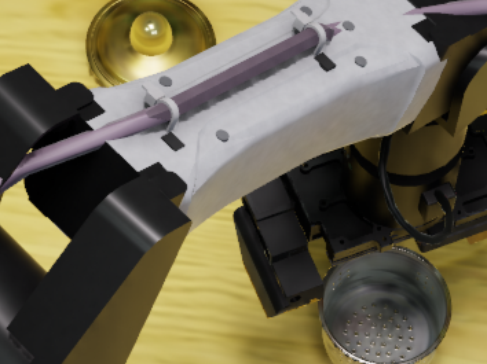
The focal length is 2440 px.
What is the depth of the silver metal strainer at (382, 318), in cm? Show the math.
Real size ~ 7.4 cm
Endpoints: (323, 338), (450, 296)
Size in the image = sqrt((450 - 323)**2 + (338 - 296)**2) = 134 px
Distance = focal length * real size / size in the image = 2440 * 7.4 / 134 = 134.7 cm
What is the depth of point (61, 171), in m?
0.930
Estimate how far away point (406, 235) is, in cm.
120.4
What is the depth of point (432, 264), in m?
1.341
